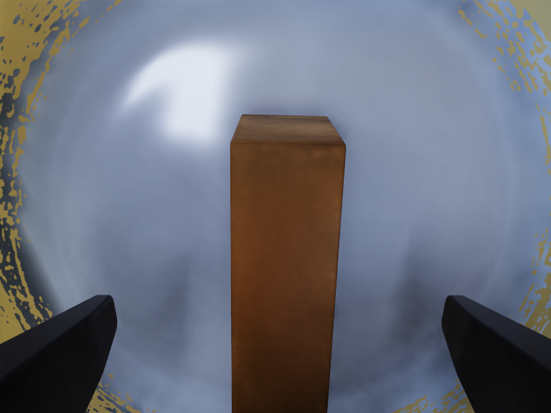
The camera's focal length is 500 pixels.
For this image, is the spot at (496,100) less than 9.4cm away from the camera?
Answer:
No
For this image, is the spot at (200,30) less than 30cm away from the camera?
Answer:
Yes
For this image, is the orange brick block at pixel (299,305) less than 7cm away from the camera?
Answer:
No
